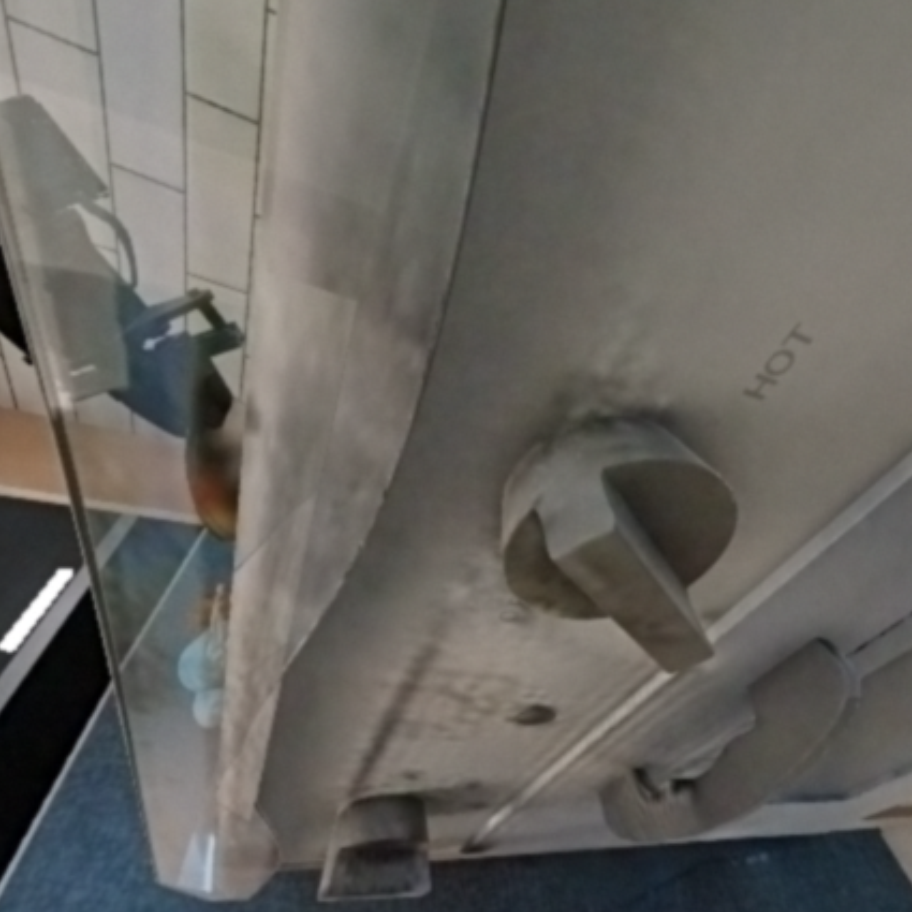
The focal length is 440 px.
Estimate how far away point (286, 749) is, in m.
0.138
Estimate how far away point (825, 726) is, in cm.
12.0
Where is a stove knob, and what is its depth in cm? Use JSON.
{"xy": [625, 505], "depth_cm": 6.5}
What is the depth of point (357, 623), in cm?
10.1
